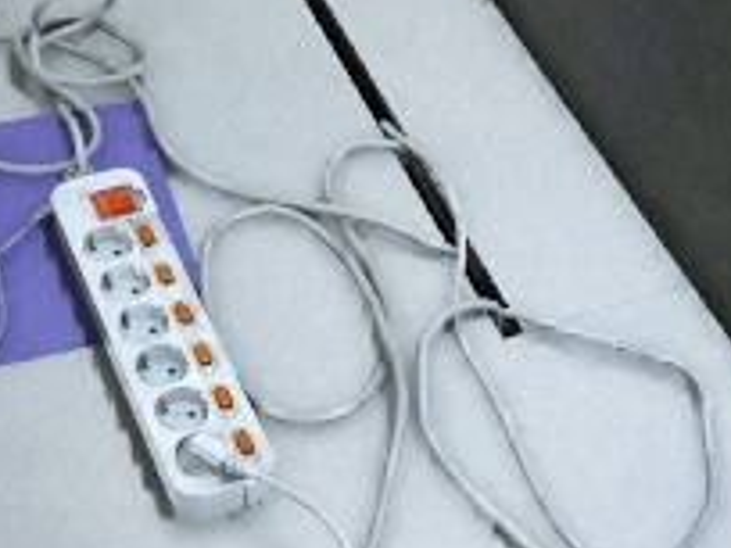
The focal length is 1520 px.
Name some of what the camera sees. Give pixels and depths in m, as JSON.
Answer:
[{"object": "white power strip", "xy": [91, 209], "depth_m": 1.219}, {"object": "thick power cord", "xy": [385, 306], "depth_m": 1.216}]

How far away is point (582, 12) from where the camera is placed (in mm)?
1320

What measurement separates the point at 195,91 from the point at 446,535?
498 mm

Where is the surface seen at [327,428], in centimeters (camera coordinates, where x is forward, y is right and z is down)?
(114.8, -2.7, 11.5)

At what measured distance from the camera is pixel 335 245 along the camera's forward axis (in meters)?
1.255

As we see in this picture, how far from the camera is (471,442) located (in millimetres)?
1147

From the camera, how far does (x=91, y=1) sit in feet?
4.747

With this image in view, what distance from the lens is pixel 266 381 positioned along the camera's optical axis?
1.172 meters

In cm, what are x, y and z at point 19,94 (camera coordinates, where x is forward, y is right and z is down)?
(135.8, -30.2, -15.8)

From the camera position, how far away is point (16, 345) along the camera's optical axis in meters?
1.179

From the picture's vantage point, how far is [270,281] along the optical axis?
1.237 meters

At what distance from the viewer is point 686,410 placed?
1178 mm
